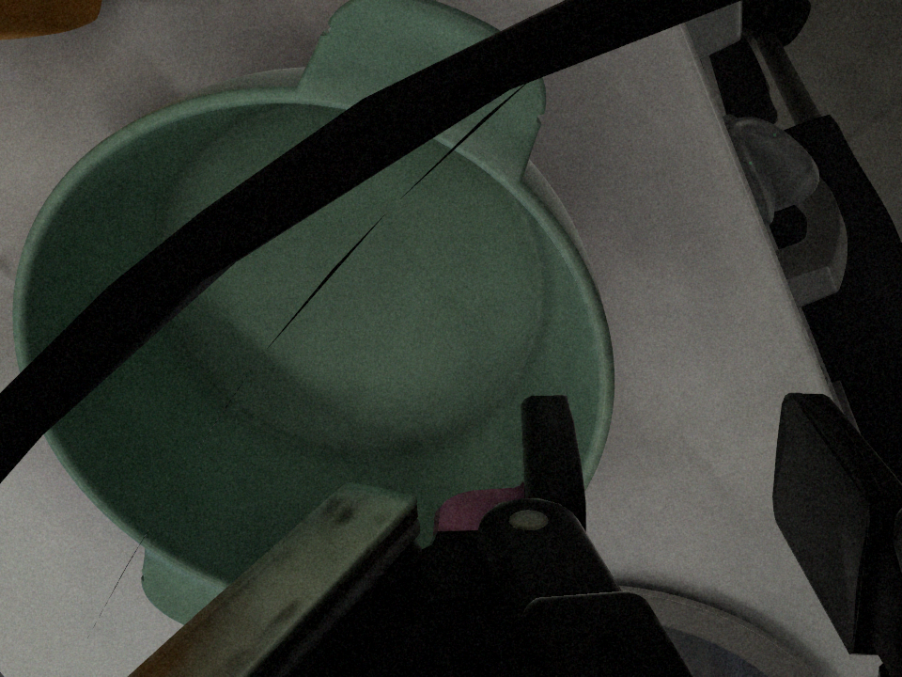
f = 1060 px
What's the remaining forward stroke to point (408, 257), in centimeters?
7.4cm.
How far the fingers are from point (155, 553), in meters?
0.122m.
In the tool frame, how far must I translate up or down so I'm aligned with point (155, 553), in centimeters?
Down: 5.2cm.
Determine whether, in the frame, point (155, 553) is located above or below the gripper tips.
Below.
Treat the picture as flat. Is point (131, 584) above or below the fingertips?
Below.
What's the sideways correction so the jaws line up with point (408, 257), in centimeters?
Left: 4.6cm.
